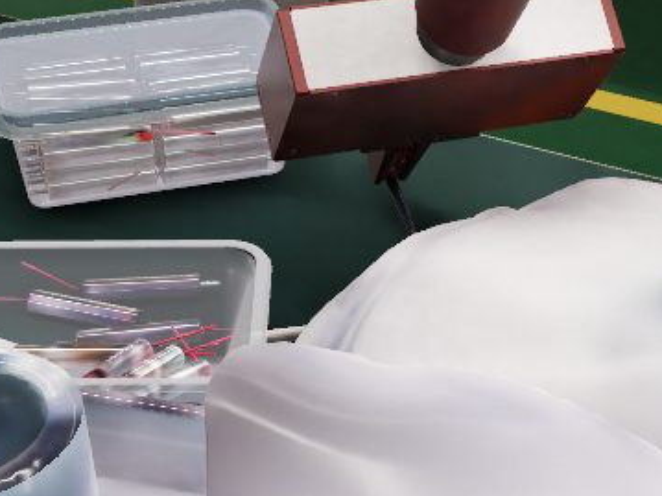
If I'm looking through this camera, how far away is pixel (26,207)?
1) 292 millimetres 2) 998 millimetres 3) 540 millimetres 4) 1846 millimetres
2
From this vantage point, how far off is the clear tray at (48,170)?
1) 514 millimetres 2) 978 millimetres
2
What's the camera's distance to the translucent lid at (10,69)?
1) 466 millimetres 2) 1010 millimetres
2
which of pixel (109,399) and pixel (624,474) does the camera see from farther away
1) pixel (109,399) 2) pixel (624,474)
1
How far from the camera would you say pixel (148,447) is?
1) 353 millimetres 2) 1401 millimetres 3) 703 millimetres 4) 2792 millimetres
3
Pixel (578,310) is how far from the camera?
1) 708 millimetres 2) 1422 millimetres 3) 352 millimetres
1
